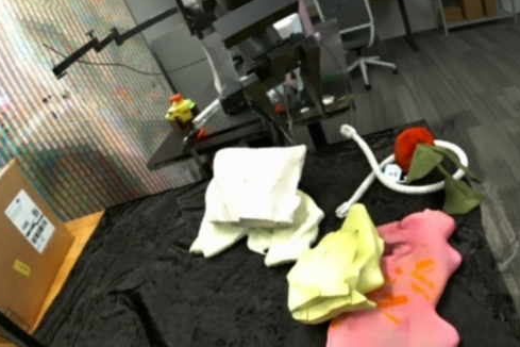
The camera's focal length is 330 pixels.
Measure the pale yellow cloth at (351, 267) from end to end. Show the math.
Physical size ≈ 14.4 cm
Edges: (298, 320), (381, 238)
Size in the image = √((381 - 298)² + (320 - 238)²) = 117 px
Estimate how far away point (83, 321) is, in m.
0.548
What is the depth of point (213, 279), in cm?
53.7
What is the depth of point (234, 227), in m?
0.592
